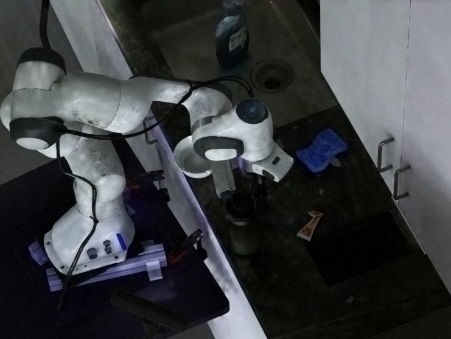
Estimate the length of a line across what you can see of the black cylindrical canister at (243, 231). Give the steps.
True span ≈ 8.1 cm
Edge pixels: (227, 231), (261, 231)
Apparent span = 261 - 227 = 34 px
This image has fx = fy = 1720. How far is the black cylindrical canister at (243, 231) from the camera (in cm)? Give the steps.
Distance from the camera = focal length × true span / apparent span = 1720 × 8.1 / 34 = 409.8 cm
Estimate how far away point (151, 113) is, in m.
4.485
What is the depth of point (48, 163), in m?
4.427
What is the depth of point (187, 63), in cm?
461.9
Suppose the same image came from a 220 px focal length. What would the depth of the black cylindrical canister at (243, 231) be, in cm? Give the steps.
Distance from the camera = focal length × true span / apparent span = 220 × 8.1 / 34 = 52.4 cm
